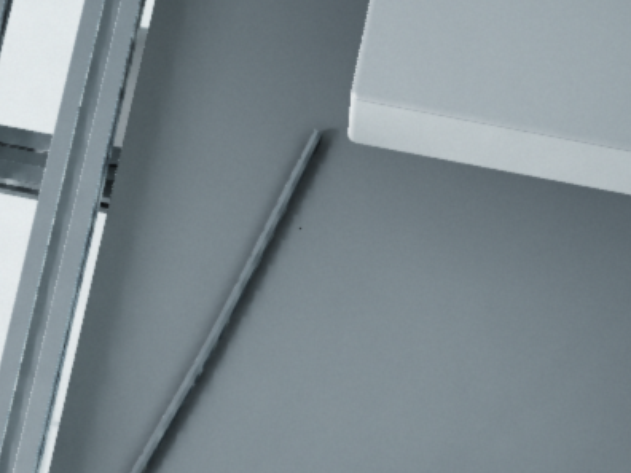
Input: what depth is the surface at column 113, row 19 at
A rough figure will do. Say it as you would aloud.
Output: six feet
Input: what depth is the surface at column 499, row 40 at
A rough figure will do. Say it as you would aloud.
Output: six feet
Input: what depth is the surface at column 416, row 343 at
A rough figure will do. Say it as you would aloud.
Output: six feet
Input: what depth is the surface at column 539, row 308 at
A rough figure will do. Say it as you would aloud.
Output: six feet
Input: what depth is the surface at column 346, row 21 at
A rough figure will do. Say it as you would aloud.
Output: six feet
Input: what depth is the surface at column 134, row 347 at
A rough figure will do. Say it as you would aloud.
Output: six feet
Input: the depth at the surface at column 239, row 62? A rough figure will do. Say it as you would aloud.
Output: six feet
